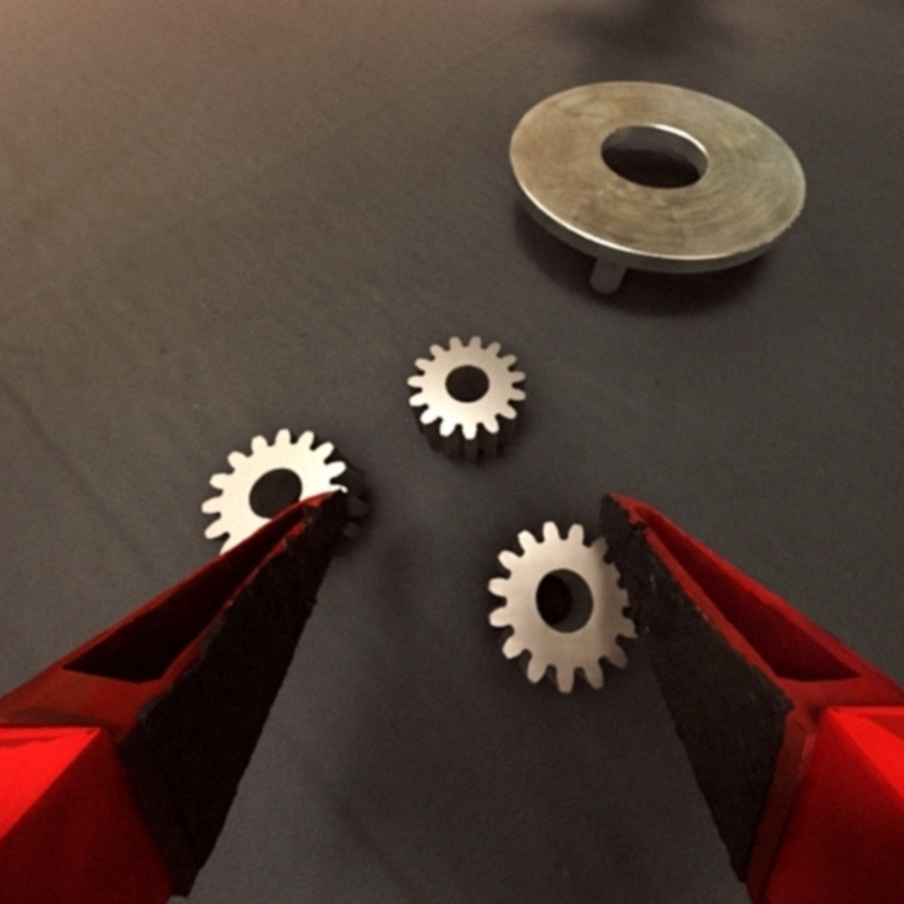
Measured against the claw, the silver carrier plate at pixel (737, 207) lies right.
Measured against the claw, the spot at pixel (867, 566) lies right.
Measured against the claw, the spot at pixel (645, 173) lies right.
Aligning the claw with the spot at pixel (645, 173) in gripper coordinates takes 9.9 cm to the right and 13.3 cm up.
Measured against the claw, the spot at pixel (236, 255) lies left.
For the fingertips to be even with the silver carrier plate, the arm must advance 9.2 cm.
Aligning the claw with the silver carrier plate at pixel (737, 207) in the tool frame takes 11.1 cm to the right and 9.6 cm up.
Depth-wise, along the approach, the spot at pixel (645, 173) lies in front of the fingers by 17.2 cm.
